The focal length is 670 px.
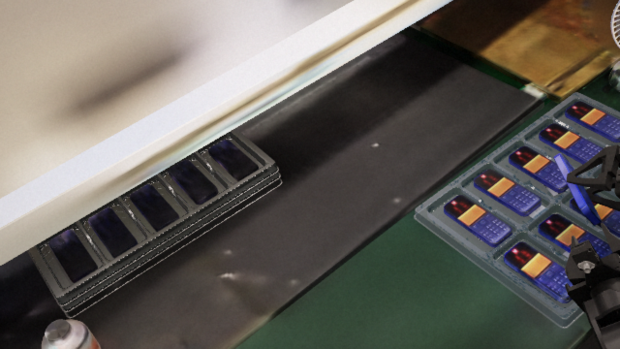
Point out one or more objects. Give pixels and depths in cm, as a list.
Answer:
- plastic tray (496,266): 111.2 cm
- blue phone (465,218): 120.0 cm

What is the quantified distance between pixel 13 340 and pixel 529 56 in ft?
3.978

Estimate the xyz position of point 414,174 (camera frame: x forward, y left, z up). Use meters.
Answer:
(1.304, -0.204, -0.001)

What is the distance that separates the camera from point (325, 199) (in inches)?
50.97

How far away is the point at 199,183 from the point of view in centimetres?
130.7

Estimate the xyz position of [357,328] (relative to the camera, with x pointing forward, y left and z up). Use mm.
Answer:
(1092, -79, -252)

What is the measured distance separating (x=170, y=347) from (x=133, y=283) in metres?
0.169

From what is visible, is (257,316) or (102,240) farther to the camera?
(102,240)

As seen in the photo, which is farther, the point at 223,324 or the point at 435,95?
the point at 435,95

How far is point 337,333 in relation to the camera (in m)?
1.092

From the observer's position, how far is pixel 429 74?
5.018 ft

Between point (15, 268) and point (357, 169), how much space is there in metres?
0.698

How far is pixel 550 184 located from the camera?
1227mm

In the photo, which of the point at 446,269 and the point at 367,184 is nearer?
the point at 446,269

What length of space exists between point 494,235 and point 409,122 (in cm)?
35.3

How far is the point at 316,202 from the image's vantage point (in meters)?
1.293

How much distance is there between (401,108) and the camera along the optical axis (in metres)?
1.458

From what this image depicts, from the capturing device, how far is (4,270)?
1291 millimetres
